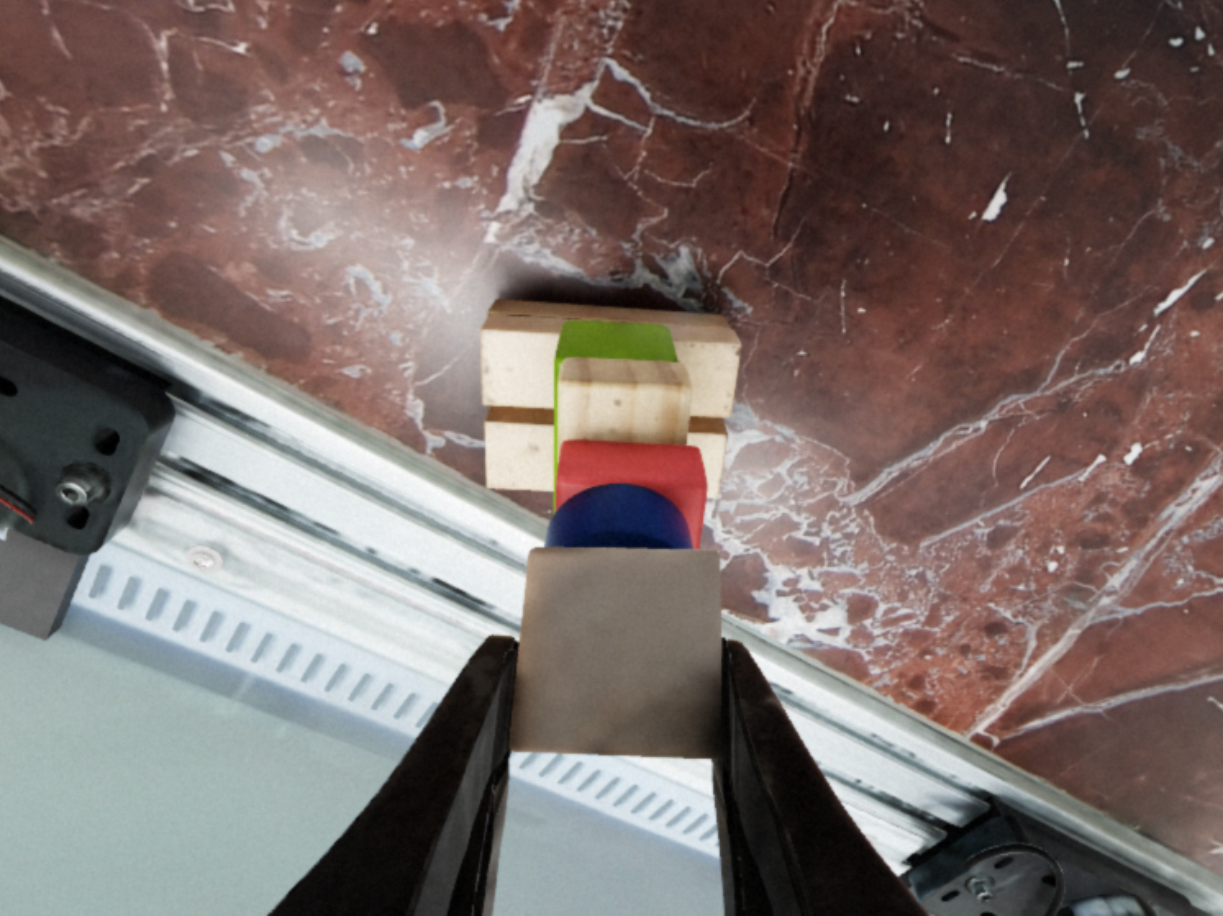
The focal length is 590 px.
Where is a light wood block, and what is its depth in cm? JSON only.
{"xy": [658, 394], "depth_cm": 12.4}
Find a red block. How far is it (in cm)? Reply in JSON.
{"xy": [654, 461], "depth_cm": 12.2}
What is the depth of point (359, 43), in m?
0.16
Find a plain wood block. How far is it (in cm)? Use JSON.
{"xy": [584, 310], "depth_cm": 18.6}
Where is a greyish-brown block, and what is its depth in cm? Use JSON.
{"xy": [651, 674], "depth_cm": 8.4}
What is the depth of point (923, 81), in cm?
16.6
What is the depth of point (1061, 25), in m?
0.16
